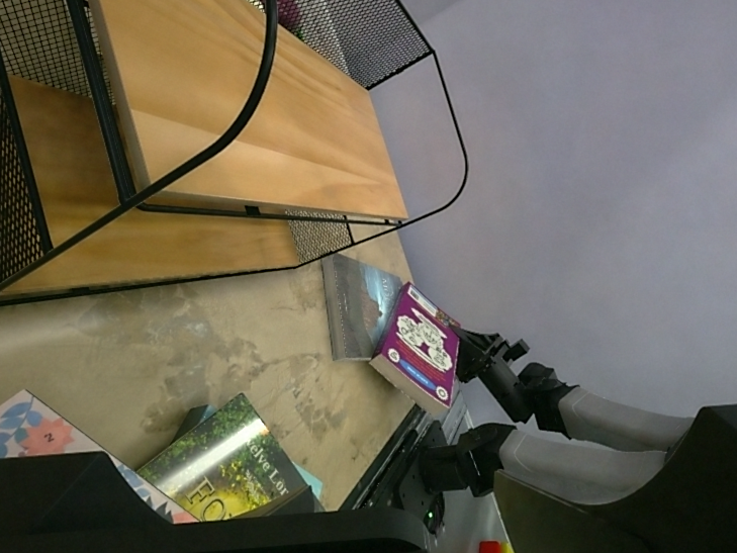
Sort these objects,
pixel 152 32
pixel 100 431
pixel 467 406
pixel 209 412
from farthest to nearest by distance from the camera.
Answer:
1. pixel 467 406
2. pixel 209 412
3. pixel 100 431
4. pixel 152 32

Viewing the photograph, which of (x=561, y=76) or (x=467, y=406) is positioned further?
(x=467, y=406)

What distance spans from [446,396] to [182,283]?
0.380 metres

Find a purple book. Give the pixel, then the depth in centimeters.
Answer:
(397,355), 54.9 centimeters

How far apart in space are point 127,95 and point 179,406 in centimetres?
24.5

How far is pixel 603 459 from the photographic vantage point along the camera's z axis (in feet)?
1.484

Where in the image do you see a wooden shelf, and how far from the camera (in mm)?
[233, 166], 206 mm

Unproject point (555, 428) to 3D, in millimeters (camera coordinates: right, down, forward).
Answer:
(308, 246, 613)

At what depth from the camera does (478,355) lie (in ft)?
2.143

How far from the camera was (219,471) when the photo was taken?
289 millimetres

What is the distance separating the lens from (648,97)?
64.3cm

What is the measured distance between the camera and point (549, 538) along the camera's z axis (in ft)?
0.322

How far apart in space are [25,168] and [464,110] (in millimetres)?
762

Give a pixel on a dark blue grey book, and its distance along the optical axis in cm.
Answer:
(346, 282), 54.9 cm

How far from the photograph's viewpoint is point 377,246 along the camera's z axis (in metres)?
0.726

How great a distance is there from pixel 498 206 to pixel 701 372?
483 mm

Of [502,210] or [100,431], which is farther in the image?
[502,210]

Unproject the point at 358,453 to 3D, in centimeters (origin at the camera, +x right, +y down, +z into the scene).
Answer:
(-1.0, 22.5, 50.1)

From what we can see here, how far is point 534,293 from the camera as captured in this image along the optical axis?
30.74 inches

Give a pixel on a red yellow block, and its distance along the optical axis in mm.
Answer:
(493,547), 691 mm

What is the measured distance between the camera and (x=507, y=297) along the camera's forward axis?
0.807m
